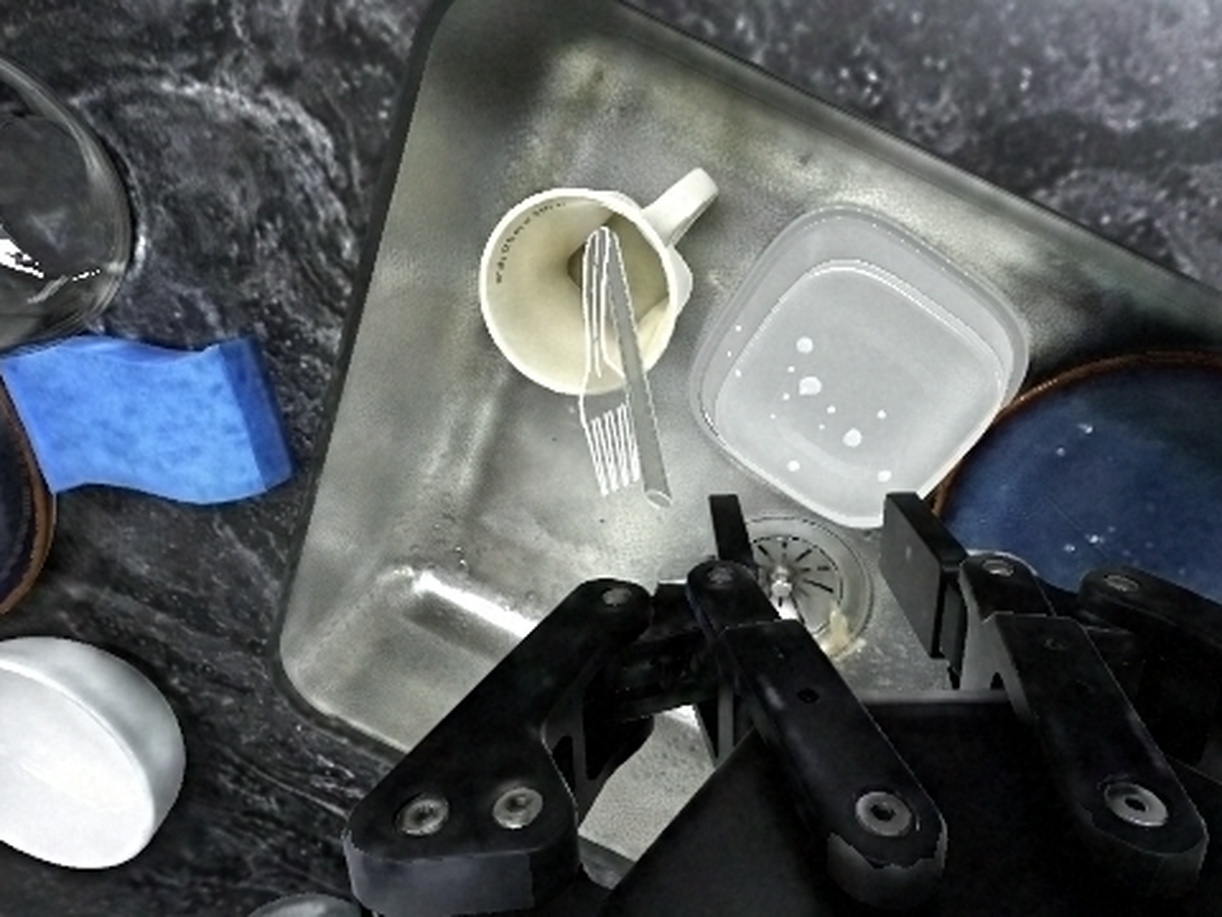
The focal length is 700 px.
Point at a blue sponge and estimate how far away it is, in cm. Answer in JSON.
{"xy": [123, 396], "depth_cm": 30.8}
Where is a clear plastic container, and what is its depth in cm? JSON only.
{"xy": [798, 368], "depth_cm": 36.8}
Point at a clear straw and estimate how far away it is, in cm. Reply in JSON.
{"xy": [619, 296], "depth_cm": 35.3}
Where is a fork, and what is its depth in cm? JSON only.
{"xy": [599, 398], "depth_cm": 32.4}
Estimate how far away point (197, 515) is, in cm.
35.5
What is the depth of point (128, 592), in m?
0.381
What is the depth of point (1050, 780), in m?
0.075
